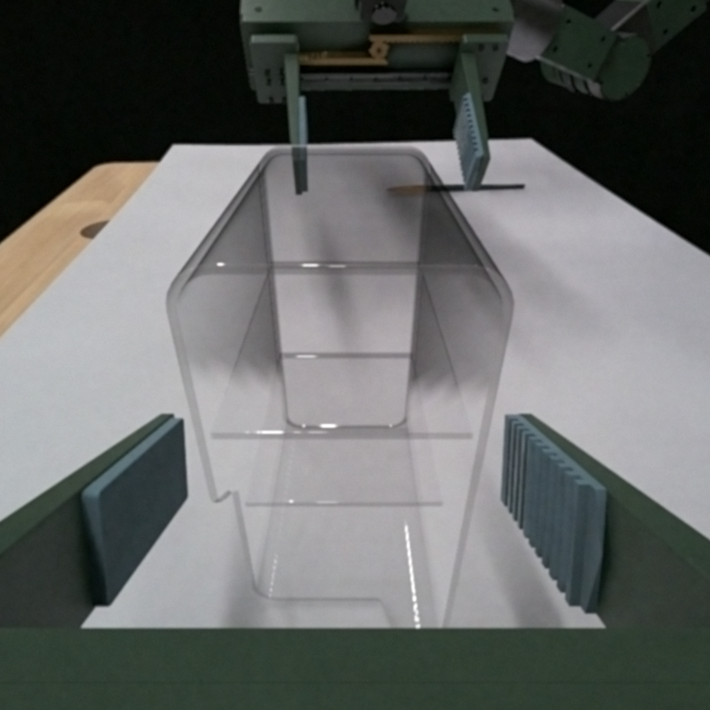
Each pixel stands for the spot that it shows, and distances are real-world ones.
the spot at pixel 642,457 distance from the spot at pixel 561,50: 446 millimetres
Euclidean the spot at pixel 338,81–the spot at pixel 461,79: 74 millimetres
3D dist the spot at pixel 164,547 to the spot at pixel 187,623: 32 millimetres
camera-to-spot at pixel 461,79 distance: 286 millimetres
the spot at pixel 338,81 camera depth: 306 millimetres
estimated depth of the spot at pixel 183,230: 437 millimetres
the spot at pixel 164,547 vs the spot at pixel 561,50 closest: the spot at pixel 164,547
depth of the spot at pixel 187,623: 163 millimetres
